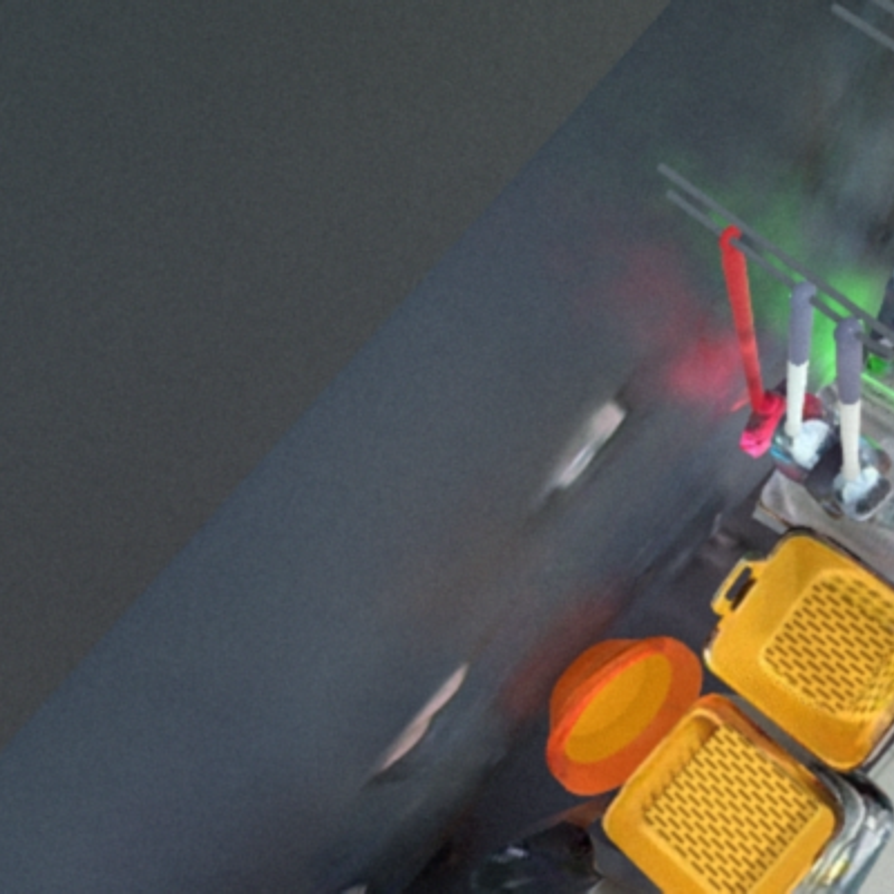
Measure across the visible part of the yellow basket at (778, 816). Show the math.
Actual size ≈ 22.0 cm
Opposite edges: (650, 754), (795, 884)
Size in the image = sqrt((795 - 650)^2 + (884 - 754)^2) = 195 px
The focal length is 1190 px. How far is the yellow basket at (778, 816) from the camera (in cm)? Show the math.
Distance from the camera = focal length * actual size / size in the image = 1190 * 22.0 / 195 = 134.3 cm
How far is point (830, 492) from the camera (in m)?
1.193
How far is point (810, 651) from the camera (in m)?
1.434
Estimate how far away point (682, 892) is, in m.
1.402
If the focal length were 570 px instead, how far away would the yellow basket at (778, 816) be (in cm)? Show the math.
Distance from the camera = focal length * actual size / size in the image = 570 * 22.0 / 195 = 64.3 cm
